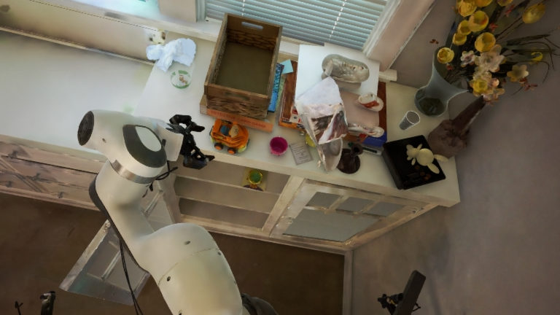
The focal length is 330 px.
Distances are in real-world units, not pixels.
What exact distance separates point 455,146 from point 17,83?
5.274 ft

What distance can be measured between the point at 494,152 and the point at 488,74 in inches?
10.45

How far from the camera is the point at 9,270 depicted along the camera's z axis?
1732 mm

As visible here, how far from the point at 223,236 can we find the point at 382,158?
3.934ft

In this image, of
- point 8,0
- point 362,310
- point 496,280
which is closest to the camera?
point 496,280

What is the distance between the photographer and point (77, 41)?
4.432ft

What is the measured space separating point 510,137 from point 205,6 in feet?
3.508

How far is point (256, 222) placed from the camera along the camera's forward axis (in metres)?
1.955

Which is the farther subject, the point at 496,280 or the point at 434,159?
the point at 434,159

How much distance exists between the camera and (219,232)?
2.003 metres

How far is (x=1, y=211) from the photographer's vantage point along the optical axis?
6.058 feet

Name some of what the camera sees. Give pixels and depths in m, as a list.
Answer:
- flat grey rectangle (303, 152): 1.103 m
- wicker basket (235, 68): 1.124 m
- crumpled cloth bag (319, 118): 0.974 m
- orange toy car (217, 133): 1.022 m
- orange cardboard box (265, 122): 1.069 m

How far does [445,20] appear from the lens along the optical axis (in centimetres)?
104.9

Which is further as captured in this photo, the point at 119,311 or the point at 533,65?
the point at 119,311

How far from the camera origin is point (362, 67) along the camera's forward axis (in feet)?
3.369

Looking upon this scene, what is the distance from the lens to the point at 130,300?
159.0 cm

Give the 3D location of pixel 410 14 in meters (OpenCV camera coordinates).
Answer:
(0.397, -0.438, 1.011)

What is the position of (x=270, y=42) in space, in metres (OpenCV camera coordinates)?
(-0.032, -0.399, 1.151)
